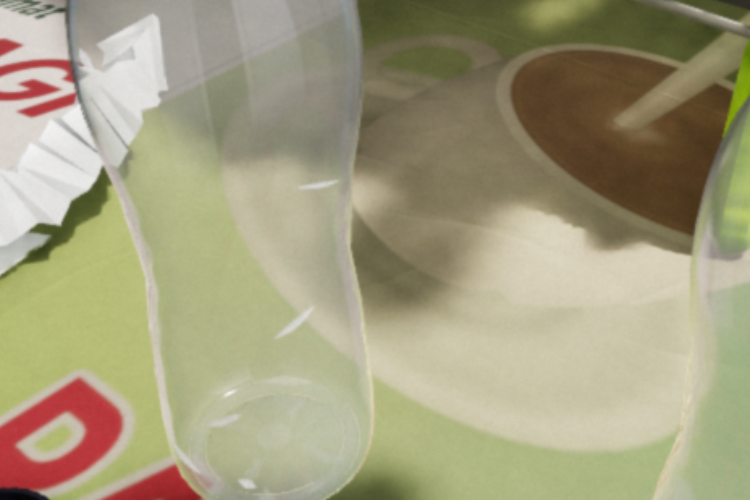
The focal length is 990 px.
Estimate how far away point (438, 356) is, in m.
0.349
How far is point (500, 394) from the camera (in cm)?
33.4
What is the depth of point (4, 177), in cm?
36.5
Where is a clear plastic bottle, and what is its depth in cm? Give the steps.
Location: (248, 73)
Opposite edges: (82, 114), (363, 86)
Size in pixels = sqrt((363 - 82)^2 + (114 - 86)^2) = 282 px
Physical size: about 6.2 cm
Depth = focal length * physical size / size in pixels = 990 * 6.2 / 282 = 21.8 cm
